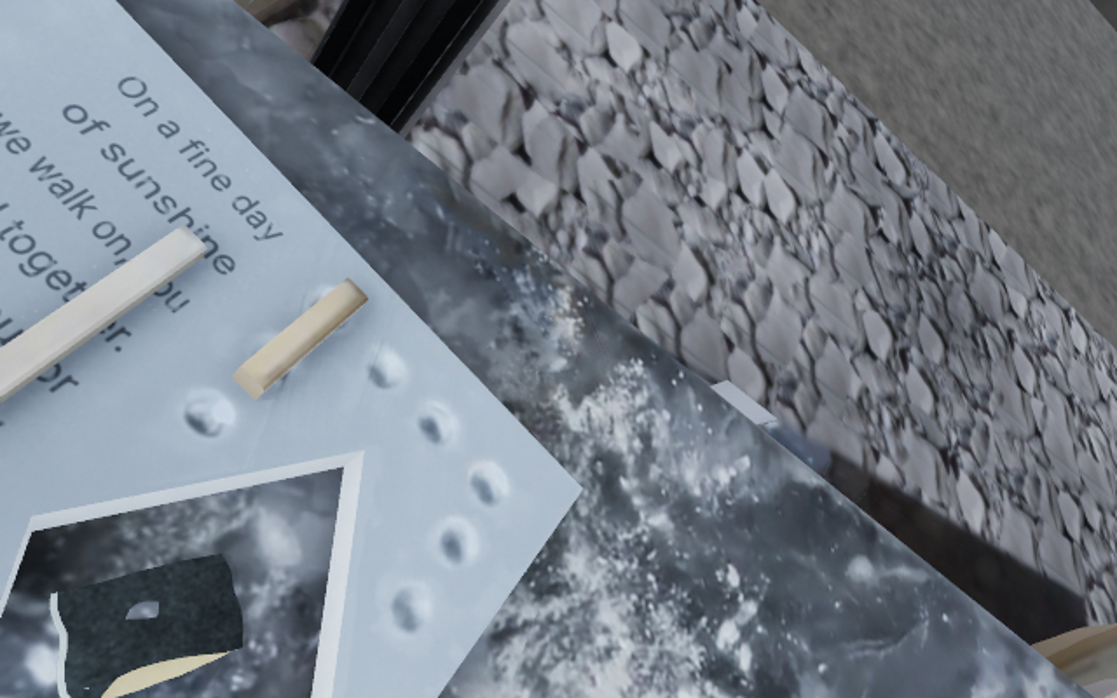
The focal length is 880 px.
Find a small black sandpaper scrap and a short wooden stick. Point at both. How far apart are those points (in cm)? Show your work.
Small black sandpaper scrap: at (138, 650), depth ≈ 21.7 cm
Short wooden stick: at (306, 328), depth ≈ 25.2 cm
Offset in the image plane ≈ 8.6 cm
Depth offset = 25.2 - 21.7 = 3.5 cm
Distance = √(offset in the image plane² + depth offset²) = √(8.6² + 3.5²) = 9.3 cm
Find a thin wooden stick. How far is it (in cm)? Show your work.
Pixel: (51, 334)
Edges: (81, 293), (105, 327)
Apparent size = √((105 - 81)² + (327 - 293)²) = 42 px
Actual size ≈ 1.0 cm
Depth = focal length × actual size / apparent size = 880 × 1.0 / 42 = 21.0 cm
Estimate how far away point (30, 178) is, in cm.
23.4
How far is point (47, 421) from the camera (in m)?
0.21
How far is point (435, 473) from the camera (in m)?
0.27
